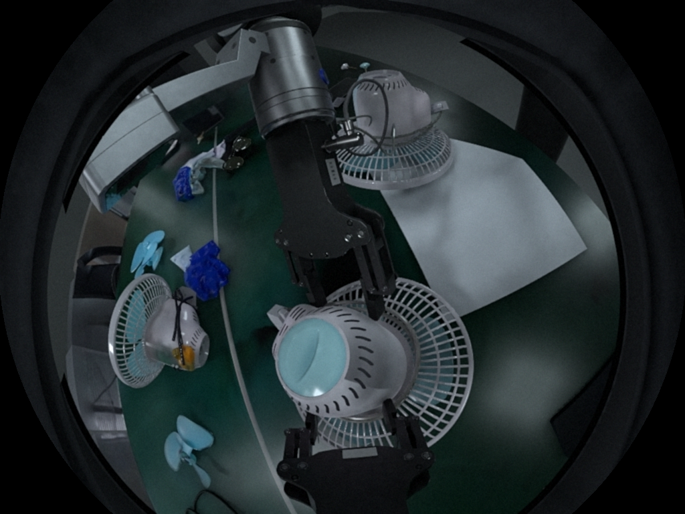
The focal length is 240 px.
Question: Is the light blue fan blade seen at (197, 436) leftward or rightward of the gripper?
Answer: left

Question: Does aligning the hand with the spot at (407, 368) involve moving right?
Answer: yes

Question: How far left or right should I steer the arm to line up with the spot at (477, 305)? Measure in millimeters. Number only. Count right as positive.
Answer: +162

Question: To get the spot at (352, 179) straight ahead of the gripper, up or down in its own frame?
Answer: up

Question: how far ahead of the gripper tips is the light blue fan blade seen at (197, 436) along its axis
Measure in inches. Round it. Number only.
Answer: 5

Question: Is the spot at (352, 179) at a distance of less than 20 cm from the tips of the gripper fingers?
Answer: no

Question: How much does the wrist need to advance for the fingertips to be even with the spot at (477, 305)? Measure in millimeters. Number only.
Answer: 84

